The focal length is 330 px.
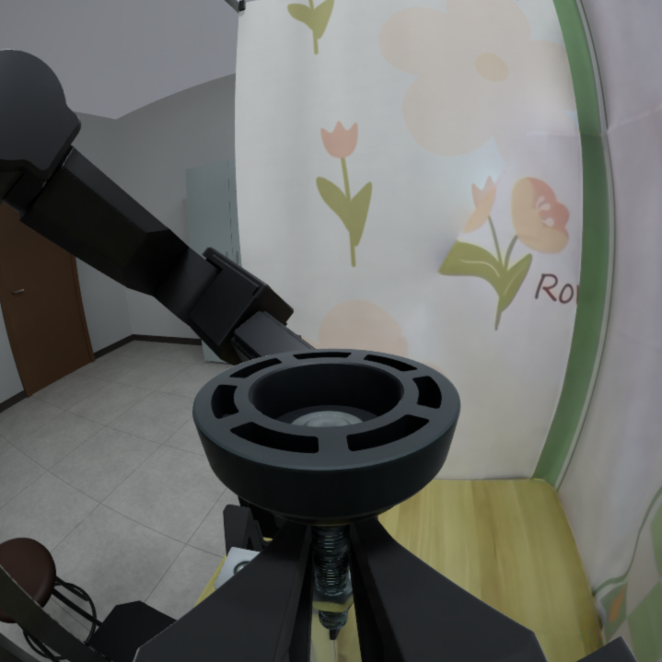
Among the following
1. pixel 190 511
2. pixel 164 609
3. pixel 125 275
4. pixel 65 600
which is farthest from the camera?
pixel 190 511

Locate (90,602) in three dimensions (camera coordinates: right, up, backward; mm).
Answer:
(-804, -904, -627)

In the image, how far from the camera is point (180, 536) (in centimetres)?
118.0

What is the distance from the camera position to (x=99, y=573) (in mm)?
891

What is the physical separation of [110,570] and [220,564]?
1.115 meters

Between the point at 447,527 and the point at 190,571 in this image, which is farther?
the point at 190,571

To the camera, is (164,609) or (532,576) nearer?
(532,576)

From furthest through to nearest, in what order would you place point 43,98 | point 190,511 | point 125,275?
point 190,511 > point 125,275 > point 43,98

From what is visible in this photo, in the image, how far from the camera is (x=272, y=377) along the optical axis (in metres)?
0.083

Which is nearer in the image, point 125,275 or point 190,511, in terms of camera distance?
point 125,275

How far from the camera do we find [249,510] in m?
0.198

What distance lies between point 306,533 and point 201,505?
165.9 centimetres

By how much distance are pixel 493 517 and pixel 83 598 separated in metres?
1.461

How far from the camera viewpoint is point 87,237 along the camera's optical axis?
0.249 meters

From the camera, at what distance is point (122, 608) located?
0.609 meters

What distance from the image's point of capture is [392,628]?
34 millimetres

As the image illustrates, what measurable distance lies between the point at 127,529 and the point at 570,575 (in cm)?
167.1

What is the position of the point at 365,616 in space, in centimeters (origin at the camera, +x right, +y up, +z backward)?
(1.0, -7.7, -6.5)

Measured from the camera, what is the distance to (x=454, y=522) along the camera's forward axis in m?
0.487

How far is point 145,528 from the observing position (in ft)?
3.911

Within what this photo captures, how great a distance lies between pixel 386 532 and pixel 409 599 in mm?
26

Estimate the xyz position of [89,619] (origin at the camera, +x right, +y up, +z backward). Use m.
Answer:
(-0.758, -0.900, -0.551)

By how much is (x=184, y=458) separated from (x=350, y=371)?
198.7 centimetres
